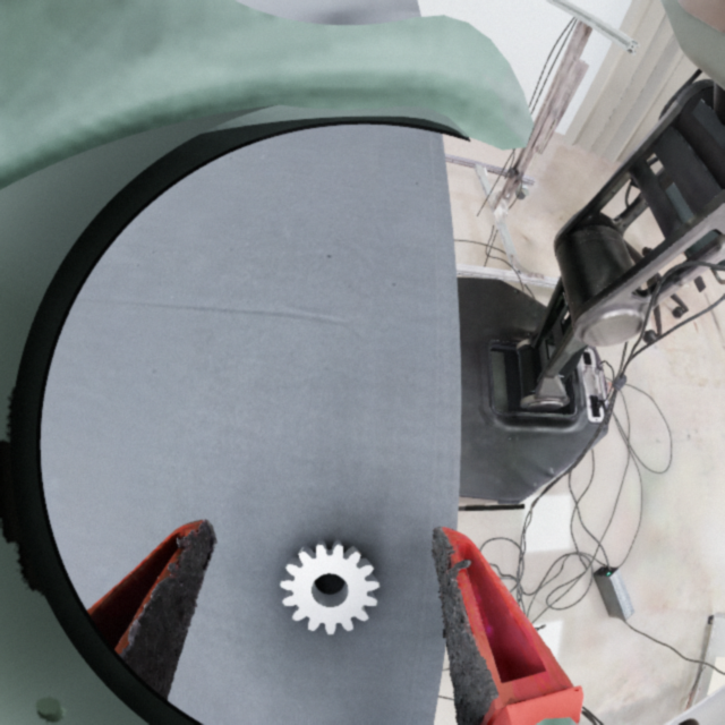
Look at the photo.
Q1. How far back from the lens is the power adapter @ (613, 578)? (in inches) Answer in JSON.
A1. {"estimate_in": 33.8}

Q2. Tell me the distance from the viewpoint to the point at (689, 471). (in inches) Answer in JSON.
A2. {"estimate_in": 44.1}

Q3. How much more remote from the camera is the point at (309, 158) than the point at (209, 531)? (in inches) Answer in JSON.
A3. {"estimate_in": 7.2}

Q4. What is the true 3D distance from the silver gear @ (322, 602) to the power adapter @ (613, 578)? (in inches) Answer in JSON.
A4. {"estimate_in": 49.9}

